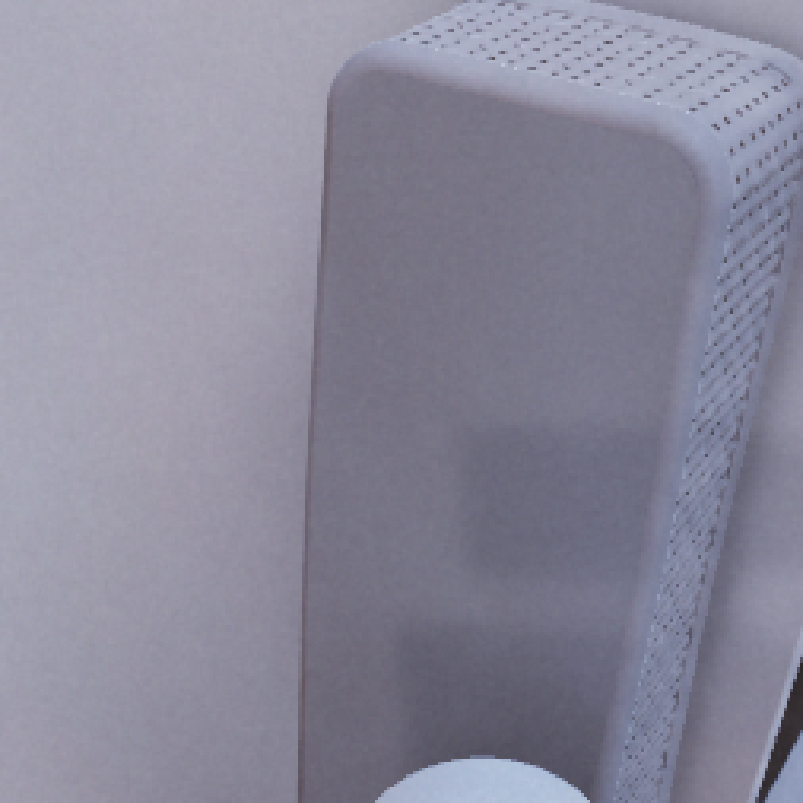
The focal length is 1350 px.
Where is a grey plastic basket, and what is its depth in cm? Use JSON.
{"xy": [490, 252], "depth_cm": 28.1}
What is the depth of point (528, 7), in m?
0.306
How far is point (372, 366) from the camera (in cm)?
30.6
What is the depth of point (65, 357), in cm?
43.5
